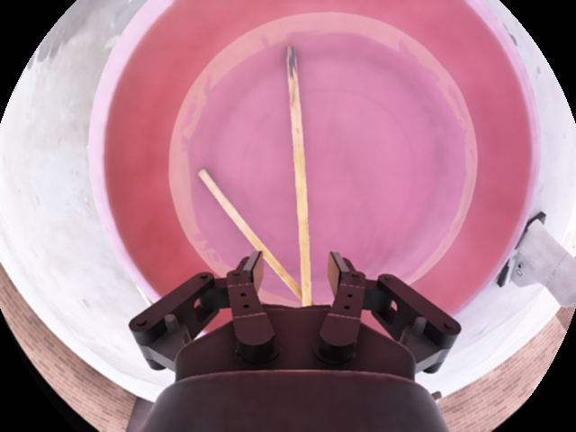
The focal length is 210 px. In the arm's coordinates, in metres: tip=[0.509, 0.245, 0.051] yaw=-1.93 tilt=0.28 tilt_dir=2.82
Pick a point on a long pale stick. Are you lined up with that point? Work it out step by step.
Long pale stick: at (259, 245)
Going straight down, the gripper lands at: (294, 214)
Gap right in the image ≈ -0.041 m
Gap up in the image ≈ -0.038 m
Image right, in the arm's axes = (cos(yaw), sin(yaw)) = (cos(-1.93), sin(-1.93)) = (-0.352, -0.936)
Image up, in the arm's axes = (-sin(yaw), cos(yaw)) = (0.936, -0.352)
Move = gap right · image right + gap up · image up = -0.041 · (-0.352, -0.936) + (-0.038) · (0.936, -0.352) = (-0.021, 0.052) m
Target = tip + move = (0.509, 0.245) + (-0.021, 0.052) = (0.488, 0.297) m
Distance to move = √((-0.021)² + 0.052²) = 0.056 m
Lined up (within 0.02 m)? 0.056 ≥ 0.02, so no
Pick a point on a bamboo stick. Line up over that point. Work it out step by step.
Bamboo stick: at (301, 185)
Going straight down, the gripper lands at: (294, 214)
Gap right in the image ≈ 0.006 m
Gap up in the image ≈ 0.038 m
Image right, in the arm's axes = (cos(yaw), sin(yaw)) = (cos(-1.93), sin(-1.93)) = (-0.352, -0.936)
Image up, in the arm's axes = (-sin(yaw), cos(yaw)) = (0.936, -0.352)
Move = gap right · image right + gap up · image up = 0.006 · (-0.352, -0.936) + 0.038 · (0.936, -0.352) = (0.033, -0.019) m
Target = tip + move = (0.509, 0.245) + (0.033, -0.019) = (0.542, 0.226) m
Distance to move = √(0.033² + (-0.019)²) = 0.038 m
Lined up to begin with (within 0.02 m)? 0.038 ≥ 0.02, so no
